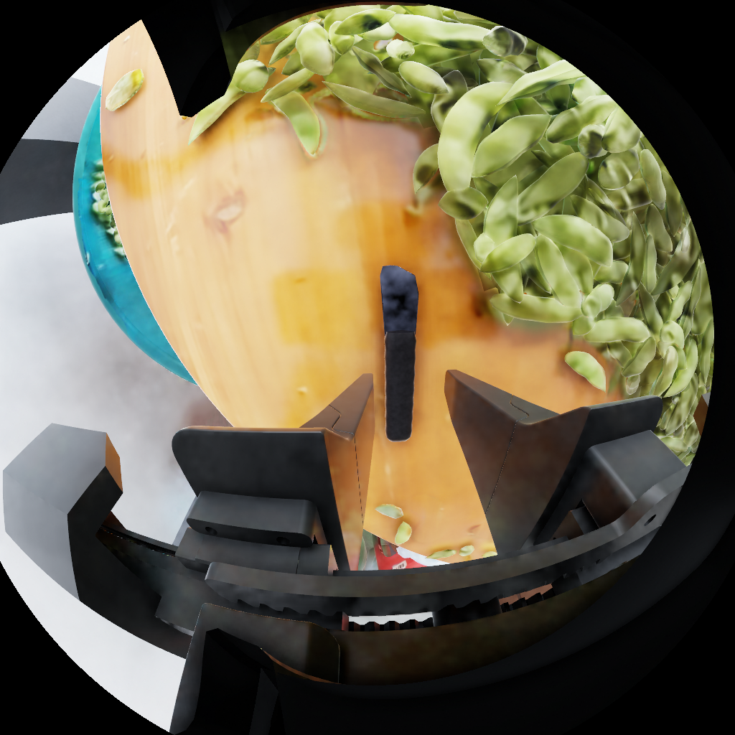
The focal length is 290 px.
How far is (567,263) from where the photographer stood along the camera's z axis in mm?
96

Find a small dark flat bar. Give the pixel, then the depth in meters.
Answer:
[400, 296], 0.115 meters

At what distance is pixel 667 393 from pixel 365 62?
219 mm

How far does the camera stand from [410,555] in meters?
0.539

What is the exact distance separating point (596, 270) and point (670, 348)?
0.195 ft

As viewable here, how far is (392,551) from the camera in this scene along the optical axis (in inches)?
57.56

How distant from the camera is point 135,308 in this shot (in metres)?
0.195

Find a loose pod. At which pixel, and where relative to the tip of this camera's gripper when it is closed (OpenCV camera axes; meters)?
(583,366), offset (0.102, -0.007, 0.012)

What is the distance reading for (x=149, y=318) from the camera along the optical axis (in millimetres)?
204

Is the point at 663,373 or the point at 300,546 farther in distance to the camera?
the point at 663,373

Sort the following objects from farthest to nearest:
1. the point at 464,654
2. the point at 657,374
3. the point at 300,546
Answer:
the point at 657,374 > the point at 300,546 > the point at 464,654

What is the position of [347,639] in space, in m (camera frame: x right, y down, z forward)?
(-0.002, 0.021, 0.015)

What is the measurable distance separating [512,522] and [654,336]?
139 millimetres

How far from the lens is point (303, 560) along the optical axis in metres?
0.039

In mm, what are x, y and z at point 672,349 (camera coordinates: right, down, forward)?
(156, -9, 86)

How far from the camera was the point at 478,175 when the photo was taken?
0.077 metres

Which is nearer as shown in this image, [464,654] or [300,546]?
[464,654]

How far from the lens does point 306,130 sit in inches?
3.28
